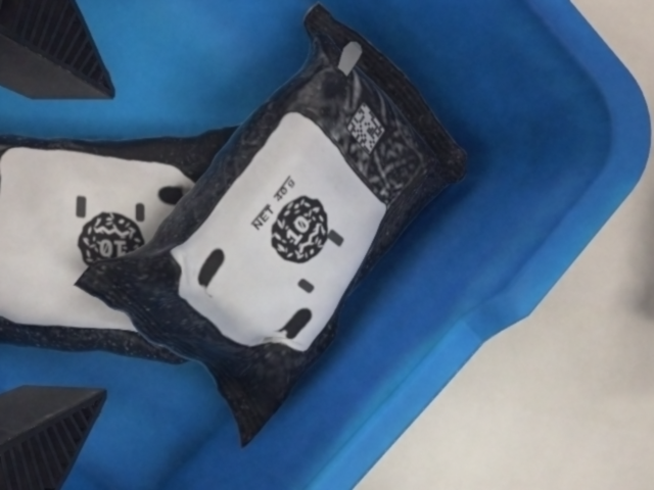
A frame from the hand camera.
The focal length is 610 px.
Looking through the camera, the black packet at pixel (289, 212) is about 18.8 centimetres away.
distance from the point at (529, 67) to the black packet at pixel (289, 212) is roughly 8.7 centimetres
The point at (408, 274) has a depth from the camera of 21.3 centimetres.
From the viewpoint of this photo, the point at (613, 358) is 26.2 centimetres away.
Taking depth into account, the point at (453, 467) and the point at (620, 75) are 16.2 centimetres apart.
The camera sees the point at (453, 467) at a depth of 24.9 centimetres.
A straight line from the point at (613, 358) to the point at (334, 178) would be 15.5 centimetres long.
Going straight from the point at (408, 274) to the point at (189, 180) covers 8.1 centimetres.
